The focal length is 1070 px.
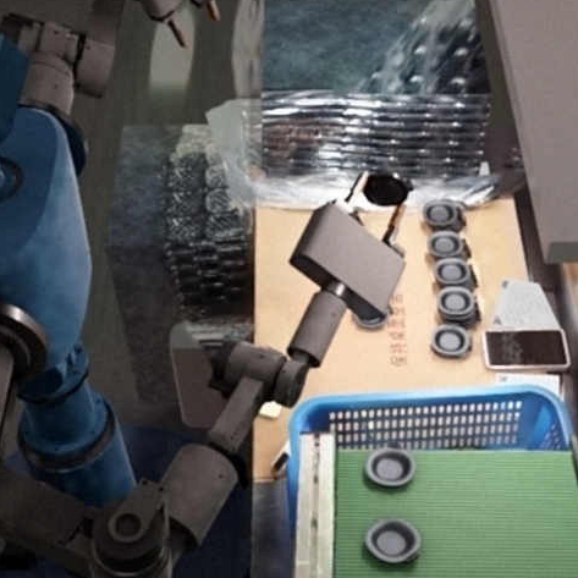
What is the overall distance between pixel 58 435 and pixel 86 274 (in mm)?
317

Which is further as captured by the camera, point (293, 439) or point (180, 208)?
point (180, 208)

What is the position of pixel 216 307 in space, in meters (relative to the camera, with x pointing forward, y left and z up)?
(2.296, 0.154, -0.039)

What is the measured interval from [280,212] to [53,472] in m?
0.611

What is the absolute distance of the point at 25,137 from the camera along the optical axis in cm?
139.4

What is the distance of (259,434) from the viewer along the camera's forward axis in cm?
163.5

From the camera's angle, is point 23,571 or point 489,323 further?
point 23,571

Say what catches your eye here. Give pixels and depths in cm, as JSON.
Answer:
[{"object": "white paper label", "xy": [534, 308], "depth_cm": 178.1}, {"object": "phone", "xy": [549, 352], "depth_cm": 170.8}, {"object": "dark round dish", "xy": [374, 193], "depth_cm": 139.6}, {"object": "blue plastic basket", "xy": [534, 397], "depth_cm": 153.8}]

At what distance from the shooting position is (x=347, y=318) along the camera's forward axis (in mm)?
1781

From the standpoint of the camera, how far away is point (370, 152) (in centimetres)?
190.5

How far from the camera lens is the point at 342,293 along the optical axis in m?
1.314

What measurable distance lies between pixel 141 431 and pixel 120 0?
2.891 ft

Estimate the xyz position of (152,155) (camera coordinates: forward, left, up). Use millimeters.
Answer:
(2332, 297, 290)

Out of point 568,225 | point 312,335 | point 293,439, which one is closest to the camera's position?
point 568,225

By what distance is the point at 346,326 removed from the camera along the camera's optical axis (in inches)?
69.65

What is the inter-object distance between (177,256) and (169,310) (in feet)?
0.583

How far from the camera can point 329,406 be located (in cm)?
153.0

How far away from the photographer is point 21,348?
4.188ft
